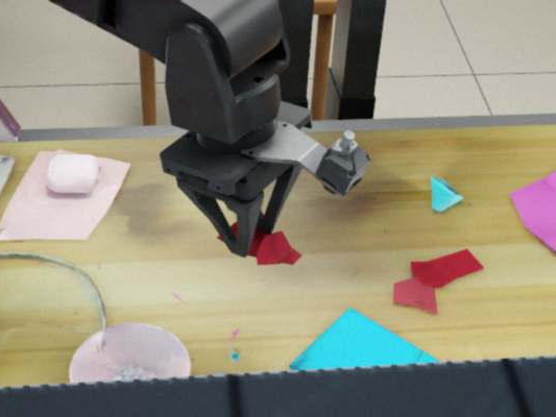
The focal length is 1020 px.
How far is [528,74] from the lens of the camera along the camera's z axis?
2.52 meters

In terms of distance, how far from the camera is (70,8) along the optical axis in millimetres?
711

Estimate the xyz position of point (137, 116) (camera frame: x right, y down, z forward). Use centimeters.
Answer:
(-32.1, -21.1, 232.5)

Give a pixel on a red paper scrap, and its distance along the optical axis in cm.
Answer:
(412, 288), 90.4 cm

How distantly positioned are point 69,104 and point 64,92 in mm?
53

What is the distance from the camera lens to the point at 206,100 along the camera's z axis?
0.67 metres

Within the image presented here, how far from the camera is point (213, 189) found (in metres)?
0.70

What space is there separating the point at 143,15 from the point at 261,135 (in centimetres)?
11.4

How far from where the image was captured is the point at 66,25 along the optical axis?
2603 mm

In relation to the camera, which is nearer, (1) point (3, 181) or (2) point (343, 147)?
(2) point (343, 147)

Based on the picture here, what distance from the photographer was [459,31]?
2.66 meters

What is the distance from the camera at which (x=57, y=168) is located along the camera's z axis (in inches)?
38.40

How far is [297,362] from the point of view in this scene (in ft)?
2.73

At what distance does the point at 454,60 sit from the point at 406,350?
180.9 cm

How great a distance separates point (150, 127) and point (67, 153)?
0.10 m

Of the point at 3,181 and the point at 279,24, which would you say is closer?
the point at 279,24

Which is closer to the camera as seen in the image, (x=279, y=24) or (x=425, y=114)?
(x=279, y=24)

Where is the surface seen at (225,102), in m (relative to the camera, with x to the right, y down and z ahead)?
(-0.034, -0.069, 0.664)

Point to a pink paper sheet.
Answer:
(51, 210)
